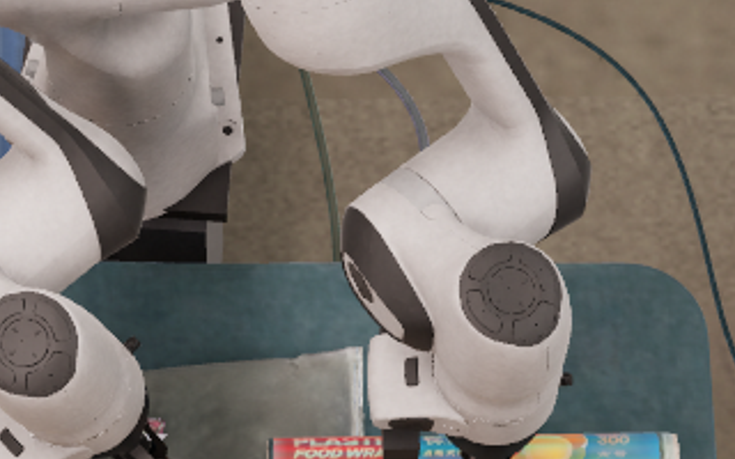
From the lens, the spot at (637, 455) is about 294 centimetres away.
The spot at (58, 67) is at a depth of 295 centimetres.
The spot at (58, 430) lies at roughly 271 centimetres from the camera.
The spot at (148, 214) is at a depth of 312 centimetres.
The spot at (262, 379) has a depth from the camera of 307 centimetres.
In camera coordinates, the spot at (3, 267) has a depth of 270 centimetres.
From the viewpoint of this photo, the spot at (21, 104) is 266 centimetres away.
